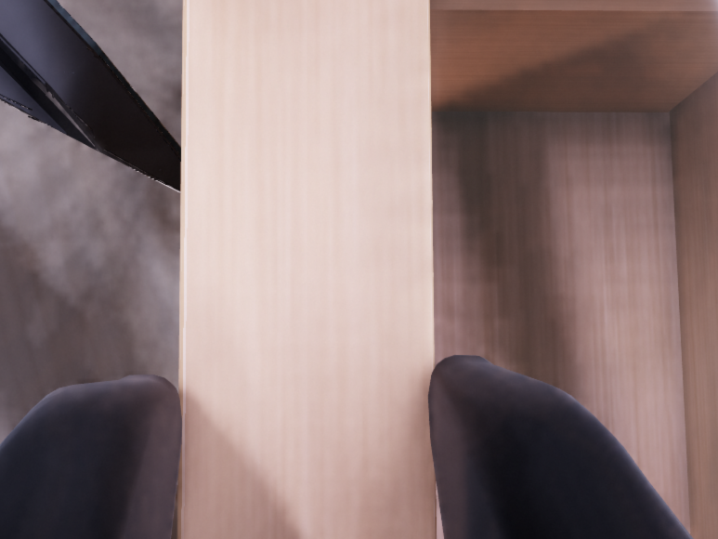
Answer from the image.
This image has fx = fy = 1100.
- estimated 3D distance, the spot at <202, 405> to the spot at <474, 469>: 1.2 in.
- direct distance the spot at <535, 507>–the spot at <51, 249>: 5.6 in.
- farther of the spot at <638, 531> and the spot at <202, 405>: The spot at <202, 405>.
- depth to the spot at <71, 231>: 7.6 in.
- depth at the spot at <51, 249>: 7.6 in.
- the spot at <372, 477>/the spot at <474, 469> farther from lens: The spot at <372, 477>.
